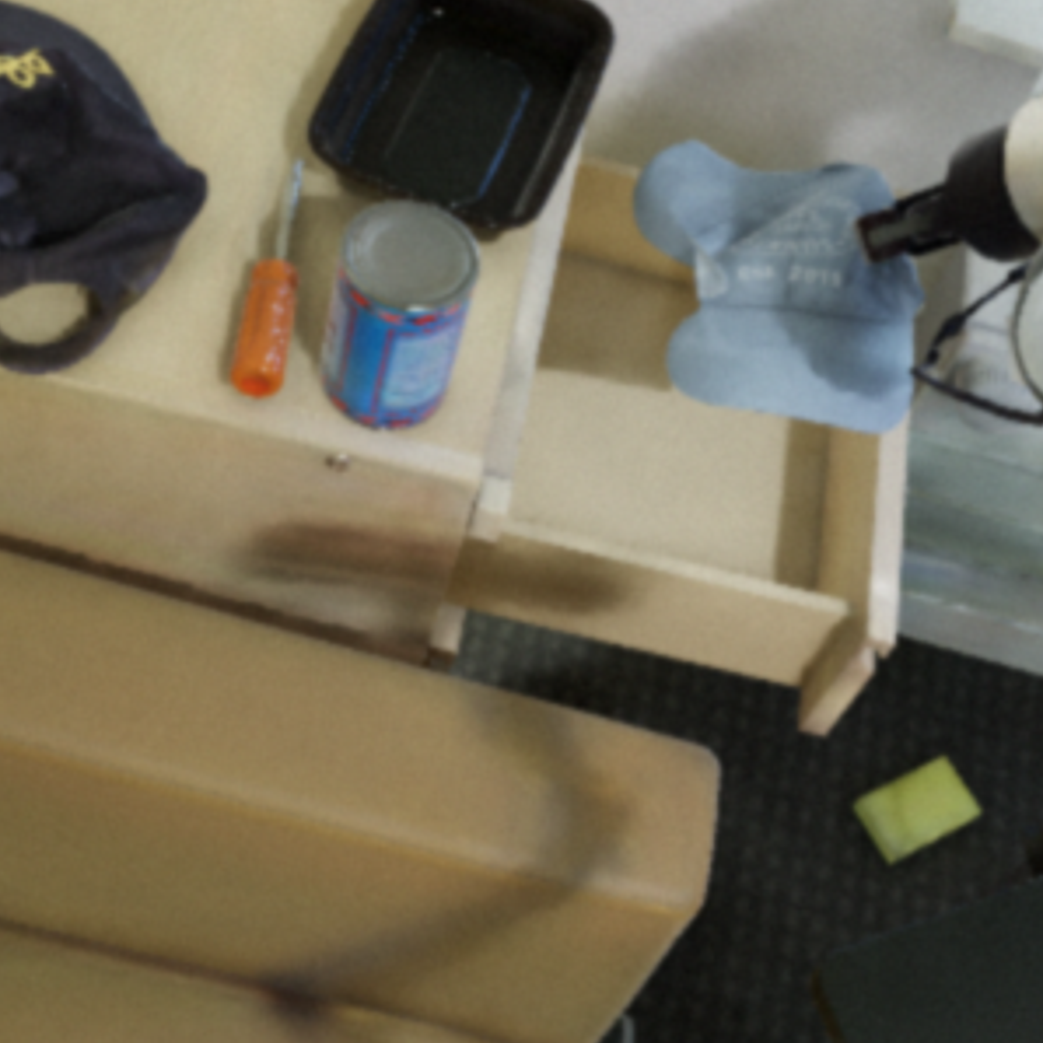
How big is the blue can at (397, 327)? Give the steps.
Physical span ≈ 13.3 cm
Opposite edges: (380, 430), (419, 203)
Span in the image = √((419 − 380)² + (430 − 203)²) = 230 px
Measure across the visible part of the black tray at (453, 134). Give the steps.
Physical span ≈ 15.3 cm
Opposite edges: (350, 43), (573, 144)
Span in the image = √((573 − 350)² + (144 − 43)²) = 245 px
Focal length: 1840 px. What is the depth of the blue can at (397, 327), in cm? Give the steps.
Distance from the camera = focal length × physical span / span in the image = 1840 × 13.3 / 230 = 106.4 cm
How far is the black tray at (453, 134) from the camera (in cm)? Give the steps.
Distance from the camera = focal length × physical span / span in the image = 1840 × 15.3 / 245 = 114.9 cm
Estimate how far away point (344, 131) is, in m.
1.140
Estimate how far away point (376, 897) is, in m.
1.019
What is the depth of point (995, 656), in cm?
175.2
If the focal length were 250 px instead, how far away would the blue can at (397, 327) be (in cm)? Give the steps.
Distance from the camera = focal length × physical span / span in the image = 250 × 13.3 / 230 = 14.5 cm
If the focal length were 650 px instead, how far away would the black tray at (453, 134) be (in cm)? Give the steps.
Distance from the camera = focal length × physical span / span in the image = 650 × 15.3 / 245 = 40.6 cm
